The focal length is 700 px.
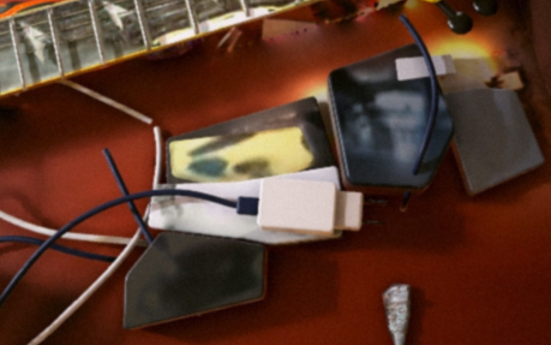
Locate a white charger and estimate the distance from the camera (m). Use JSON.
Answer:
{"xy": [325, 204], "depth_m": 0.410}

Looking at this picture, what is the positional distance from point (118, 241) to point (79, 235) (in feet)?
0.079

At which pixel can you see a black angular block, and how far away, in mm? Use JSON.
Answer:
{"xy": [156, 296], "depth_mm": 418}

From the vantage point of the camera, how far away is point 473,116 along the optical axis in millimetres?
444

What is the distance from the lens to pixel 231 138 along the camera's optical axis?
0.452 meters

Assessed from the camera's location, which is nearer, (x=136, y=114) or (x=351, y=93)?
(x=351, y=93)

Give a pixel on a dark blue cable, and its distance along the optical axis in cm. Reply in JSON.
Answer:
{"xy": [243, 202], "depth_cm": 42.1}

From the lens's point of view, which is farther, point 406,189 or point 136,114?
point 136,114

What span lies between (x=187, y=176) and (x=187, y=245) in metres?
0.049

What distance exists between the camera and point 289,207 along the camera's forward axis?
0.411m

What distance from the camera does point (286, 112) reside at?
45.4cm

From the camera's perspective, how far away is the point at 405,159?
1.382 ft

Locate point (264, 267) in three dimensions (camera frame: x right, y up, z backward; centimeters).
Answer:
(-0.7, -5.7, -42.0)

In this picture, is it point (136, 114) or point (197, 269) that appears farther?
point (136, 114)

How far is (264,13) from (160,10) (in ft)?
0.208

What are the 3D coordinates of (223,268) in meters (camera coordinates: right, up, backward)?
(-0.031, -0.058, -0.419)

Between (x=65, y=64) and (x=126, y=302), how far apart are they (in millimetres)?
147

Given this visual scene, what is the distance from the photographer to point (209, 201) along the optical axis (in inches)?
17.16

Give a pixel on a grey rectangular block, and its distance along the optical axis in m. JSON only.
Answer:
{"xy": [481, 134], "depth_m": 0.442}

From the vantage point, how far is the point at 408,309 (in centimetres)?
42.9

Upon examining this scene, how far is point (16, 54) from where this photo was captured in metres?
0.415
